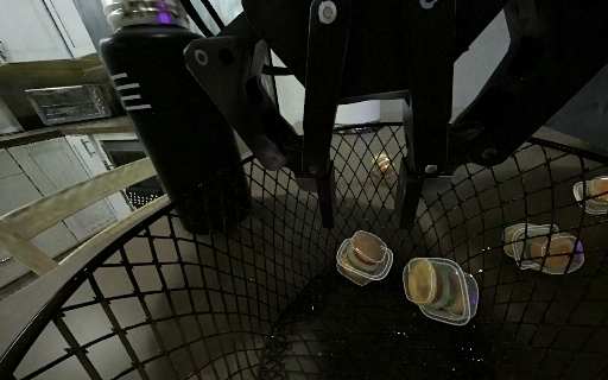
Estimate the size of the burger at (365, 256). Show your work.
Physical size ≈ 3.8 cm
Opposite edges: (351, 280), (378, 237)
Size in the image = √((378 - 351)² + (280 - 237)²) = 51 px
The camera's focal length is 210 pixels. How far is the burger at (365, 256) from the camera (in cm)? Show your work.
Distance = focal length · physical size / size in the image = 210 · 3.8 / 51 = 15.6 cm
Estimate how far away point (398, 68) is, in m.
0.070
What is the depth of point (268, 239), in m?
0.228
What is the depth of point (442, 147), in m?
0.082
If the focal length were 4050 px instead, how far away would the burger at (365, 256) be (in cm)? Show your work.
Distance = focal length · physical size / size in the image = 4050 · 3.8 / 51 = 301.8 cm
